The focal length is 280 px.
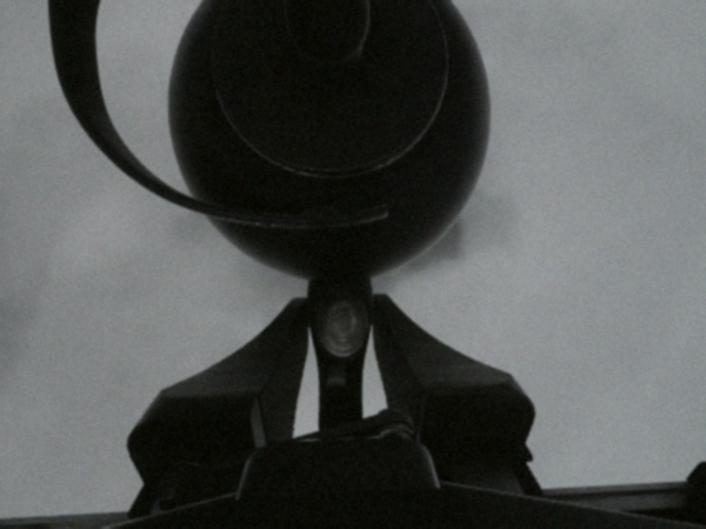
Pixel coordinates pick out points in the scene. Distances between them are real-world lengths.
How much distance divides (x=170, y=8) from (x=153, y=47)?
0.027 m

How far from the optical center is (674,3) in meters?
0.185

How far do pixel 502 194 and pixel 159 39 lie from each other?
0.236 metres

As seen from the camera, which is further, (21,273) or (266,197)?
(21,273)

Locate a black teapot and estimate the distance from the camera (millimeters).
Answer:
[429, 196], 93 millimeters

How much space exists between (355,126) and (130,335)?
17.8 cm

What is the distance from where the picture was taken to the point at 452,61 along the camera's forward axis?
0.296 feet

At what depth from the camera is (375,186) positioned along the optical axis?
0.088 metres

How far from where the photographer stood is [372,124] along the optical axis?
8.2cm

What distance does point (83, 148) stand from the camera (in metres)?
0.170

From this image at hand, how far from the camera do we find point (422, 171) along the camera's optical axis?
89mm

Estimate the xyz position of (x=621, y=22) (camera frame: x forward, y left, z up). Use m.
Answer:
(0.184, -0.177, 0.159)

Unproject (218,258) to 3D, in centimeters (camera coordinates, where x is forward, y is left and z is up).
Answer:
(16.9, 8.2, 0.4)

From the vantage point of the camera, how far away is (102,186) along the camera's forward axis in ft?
0.555

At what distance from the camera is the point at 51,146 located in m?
0.169

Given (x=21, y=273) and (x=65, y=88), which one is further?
(x=21, y=273)

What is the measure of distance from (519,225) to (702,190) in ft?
0.405
